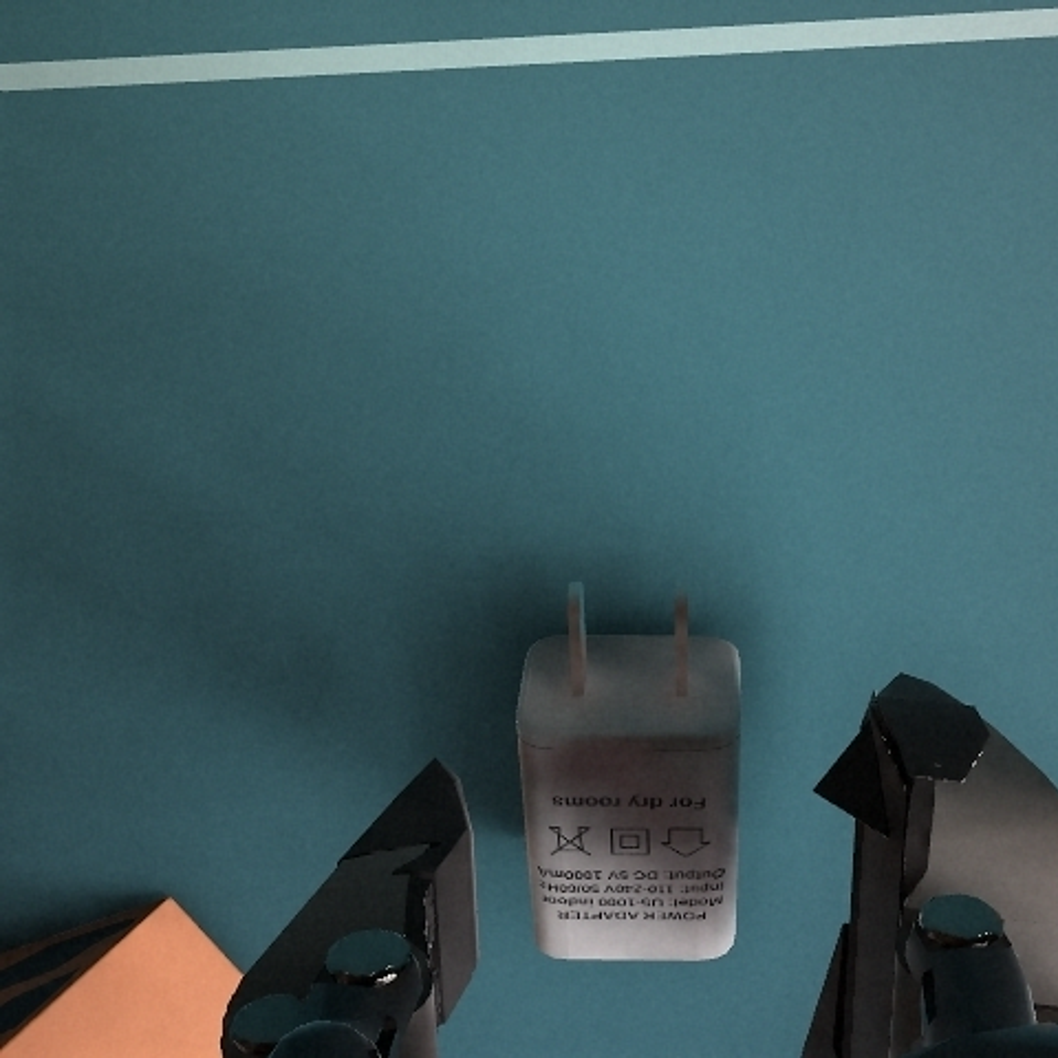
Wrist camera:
What length does the white power adapter have? Use cm. Digits only.
=> 5
Please tell me the depth of the white power adapter as seen from the camera. Use cm. Digits only.
=> 19
How wide do my fingers need to spread to hold the white power adapter? Use cm. Digits only.
=> 3
